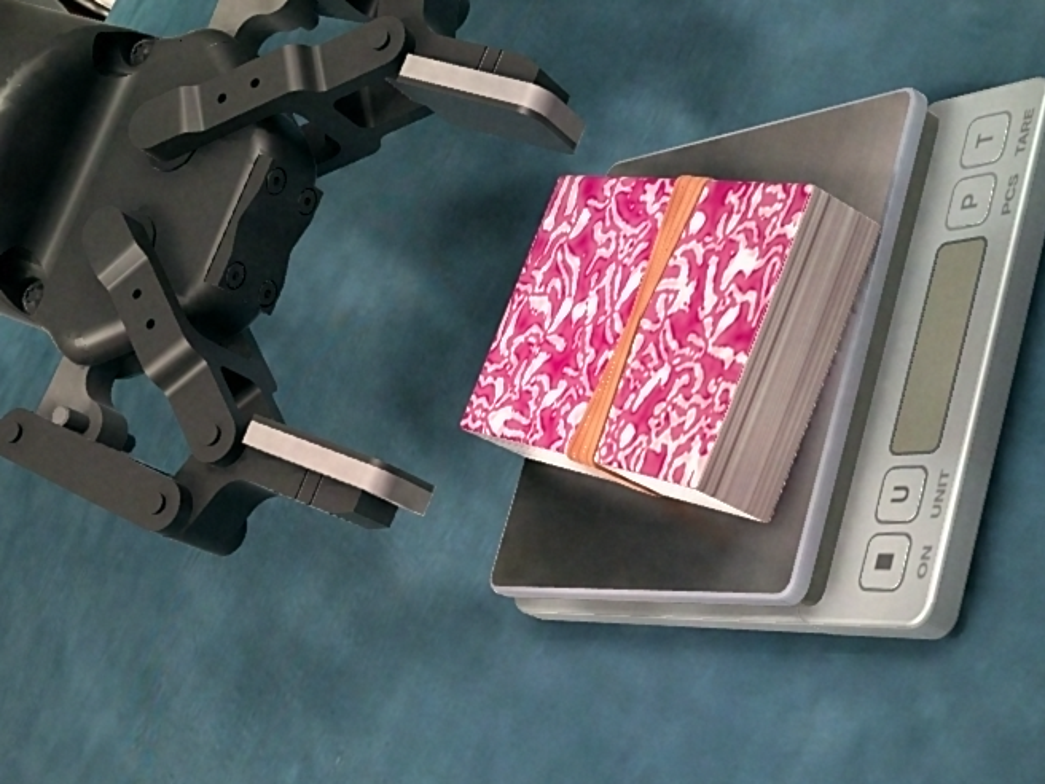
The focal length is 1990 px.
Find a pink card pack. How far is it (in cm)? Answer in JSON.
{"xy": [738, 343], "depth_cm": 35.5}
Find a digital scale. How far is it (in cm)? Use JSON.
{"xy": [862, 515], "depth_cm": 35.6}
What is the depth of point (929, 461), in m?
0.35
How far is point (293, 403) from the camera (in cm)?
57.8
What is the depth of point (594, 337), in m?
0.39
